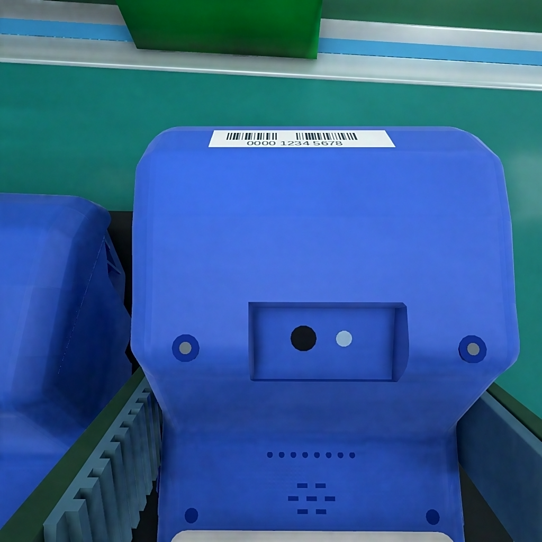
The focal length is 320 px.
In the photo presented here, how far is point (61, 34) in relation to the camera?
0.162m

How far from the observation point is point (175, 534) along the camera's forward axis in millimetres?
79

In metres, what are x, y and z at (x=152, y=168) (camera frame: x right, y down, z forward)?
(-0.024, -0.020, 0.064)

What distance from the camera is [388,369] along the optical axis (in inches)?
2.45

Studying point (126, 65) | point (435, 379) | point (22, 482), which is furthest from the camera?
point (126, 65)

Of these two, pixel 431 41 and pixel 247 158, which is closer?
pixel 247 158

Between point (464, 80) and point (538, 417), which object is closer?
point (538, 417)

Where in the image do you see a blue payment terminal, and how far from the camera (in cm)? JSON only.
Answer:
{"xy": [362, 280], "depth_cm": 5.8}

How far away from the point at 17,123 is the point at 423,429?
0.669 ft

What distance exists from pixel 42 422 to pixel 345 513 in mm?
79

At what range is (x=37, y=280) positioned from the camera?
7.6cm

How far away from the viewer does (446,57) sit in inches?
6.88

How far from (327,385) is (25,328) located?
0.069m

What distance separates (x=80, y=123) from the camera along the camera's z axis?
6.05 inches

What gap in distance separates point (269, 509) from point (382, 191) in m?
0.079

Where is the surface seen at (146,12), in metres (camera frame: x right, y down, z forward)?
(-0.056, -0.116, 0.145)

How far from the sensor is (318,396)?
0.066 meters

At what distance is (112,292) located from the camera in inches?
4.10
